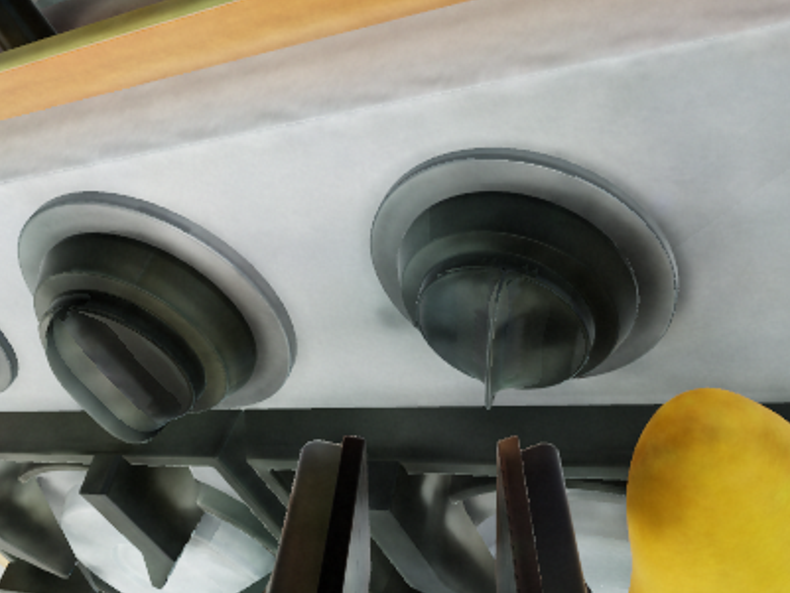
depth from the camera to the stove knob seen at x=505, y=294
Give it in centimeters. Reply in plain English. The distance between the lens and the stove knob seen at x=505, y=294 is 12.0 cm.
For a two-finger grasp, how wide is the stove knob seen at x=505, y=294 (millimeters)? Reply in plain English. The stove knob seen at x=505, y=294 measures 36 mm across.
